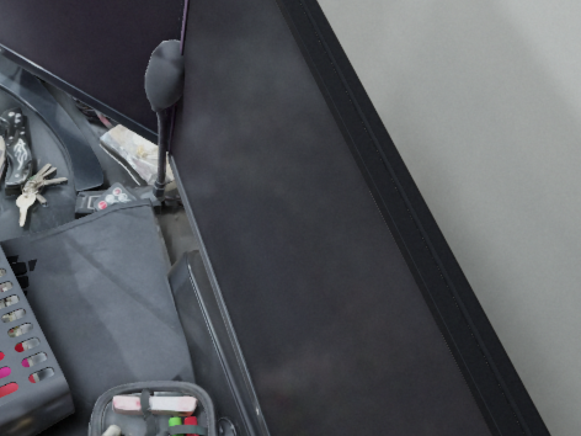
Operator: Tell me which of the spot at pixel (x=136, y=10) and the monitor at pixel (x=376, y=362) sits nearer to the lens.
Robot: monitor at pixel (x=376, y=362)
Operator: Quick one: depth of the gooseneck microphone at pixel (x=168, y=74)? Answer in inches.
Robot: 32
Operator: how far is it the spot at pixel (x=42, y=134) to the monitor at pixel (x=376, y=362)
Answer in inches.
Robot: 27
